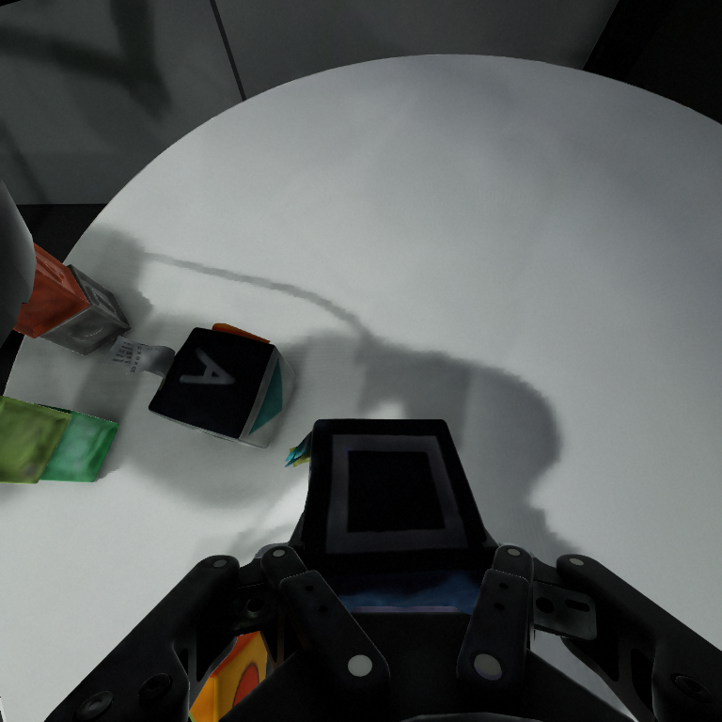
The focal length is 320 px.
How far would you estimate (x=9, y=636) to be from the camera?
251 millimetres

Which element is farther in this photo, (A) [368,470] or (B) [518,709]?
(A) [368,470]

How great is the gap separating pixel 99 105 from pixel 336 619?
1.445 m

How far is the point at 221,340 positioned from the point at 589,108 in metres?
0.586

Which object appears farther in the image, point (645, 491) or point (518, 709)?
point (645, 491)

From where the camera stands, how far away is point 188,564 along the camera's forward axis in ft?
0.873

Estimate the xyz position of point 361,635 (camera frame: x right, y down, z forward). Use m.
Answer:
(0.000, 0.061, 0.070)

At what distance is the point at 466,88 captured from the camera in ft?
1.518

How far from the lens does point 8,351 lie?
3.642ft

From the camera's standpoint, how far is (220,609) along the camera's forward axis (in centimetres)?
9.9

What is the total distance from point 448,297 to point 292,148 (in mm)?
299

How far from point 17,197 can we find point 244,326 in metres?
1.677

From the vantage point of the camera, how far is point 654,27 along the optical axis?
80.6 centimetres

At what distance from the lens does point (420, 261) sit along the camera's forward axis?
36.4 centimetres

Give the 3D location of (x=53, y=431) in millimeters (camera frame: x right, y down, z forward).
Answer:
(-239, 55, 244)

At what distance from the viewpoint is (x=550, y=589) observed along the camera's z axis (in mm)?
102

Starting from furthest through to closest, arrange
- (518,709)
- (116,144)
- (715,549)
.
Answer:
(116,144), (715,549), (518,709)
